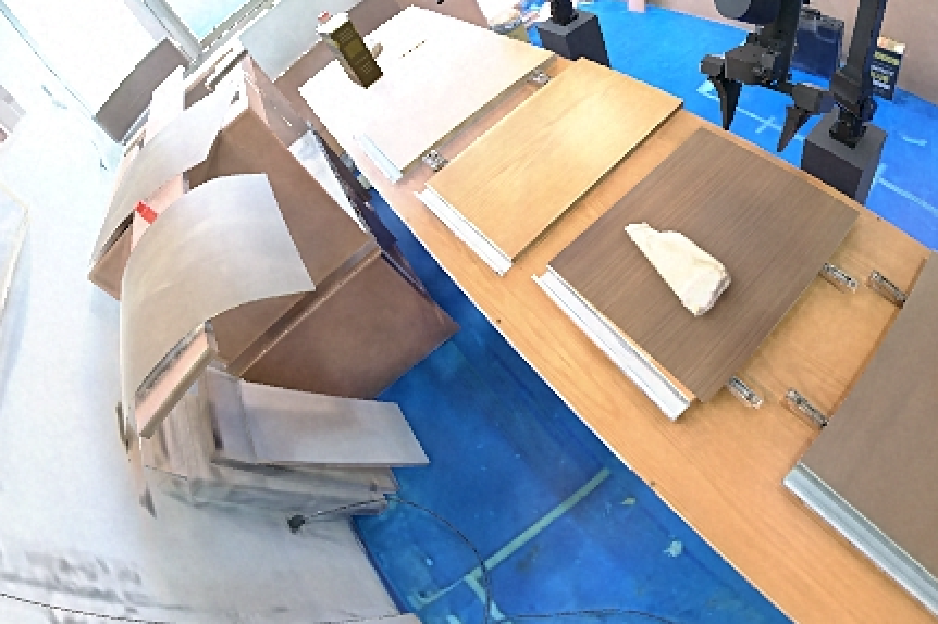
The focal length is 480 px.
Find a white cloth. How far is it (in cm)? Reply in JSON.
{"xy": [695, 275], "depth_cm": 69.1}
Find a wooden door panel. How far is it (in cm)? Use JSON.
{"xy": [556, 170], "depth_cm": 95.4}
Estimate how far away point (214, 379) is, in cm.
99.1
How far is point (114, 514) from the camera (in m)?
0.537
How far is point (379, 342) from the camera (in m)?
1.413
